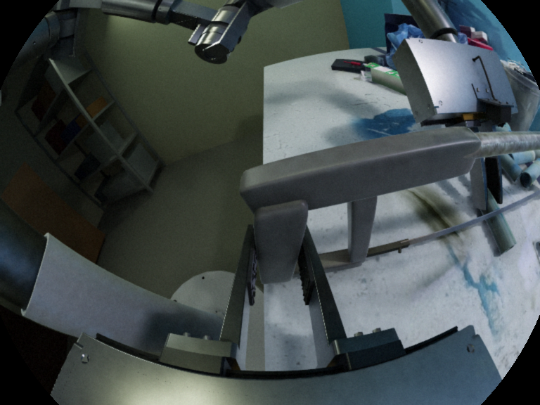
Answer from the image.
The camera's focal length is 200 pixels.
### How far from the grey-green plastic tube at column 496, row 222 is the flat black case at column 339, row 62? Measure in meters.
~0.582 metres.

### How far from the grey hacksaw at column 340, row 172 is the spot at pixel column 184, row 171? Measure in meters.
~1.936 metres.

### How far from the spot at pixel column 162, row 309 is the spot at pixel column 277, row 29? Measure in meters.
~1.660 metres.

